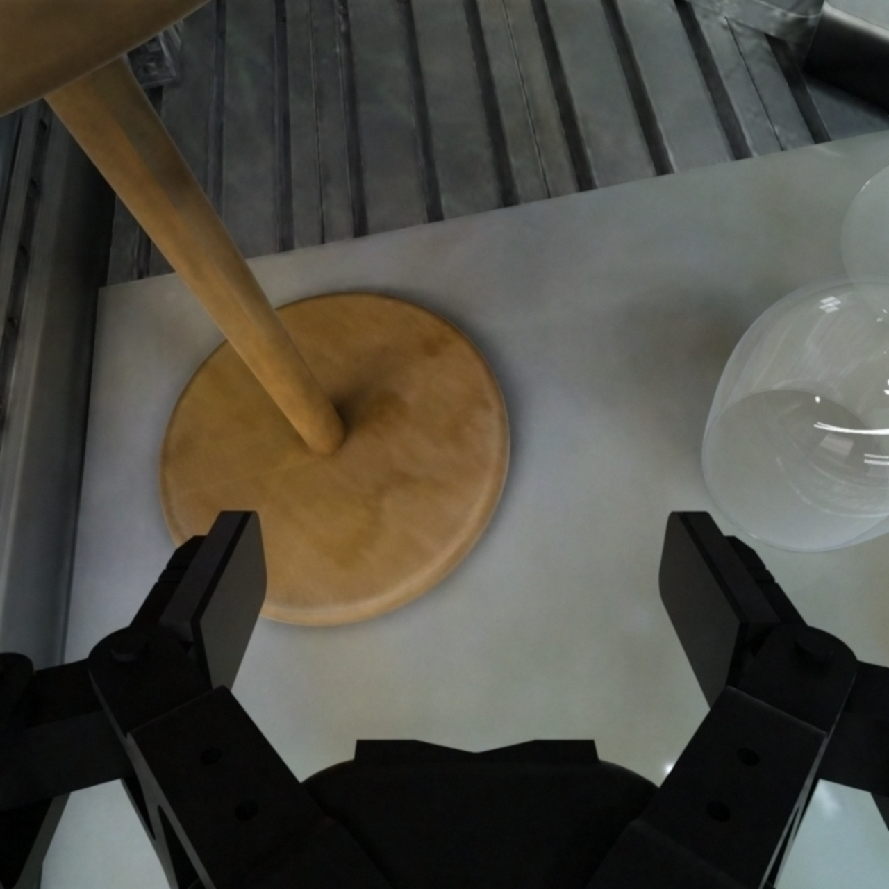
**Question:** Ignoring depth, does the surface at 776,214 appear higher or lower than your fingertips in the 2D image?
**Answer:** higher

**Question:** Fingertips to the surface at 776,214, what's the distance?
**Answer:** roughly 0.273 m

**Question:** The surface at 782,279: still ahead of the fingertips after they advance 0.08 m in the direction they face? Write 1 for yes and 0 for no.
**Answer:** 1

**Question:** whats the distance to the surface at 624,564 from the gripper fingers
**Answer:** roughly 0.145 m

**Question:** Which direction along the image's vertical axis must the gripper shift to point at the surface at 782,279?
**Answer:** up

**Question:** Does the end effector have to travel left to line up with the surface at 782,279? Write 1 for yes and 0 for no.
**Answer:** 0

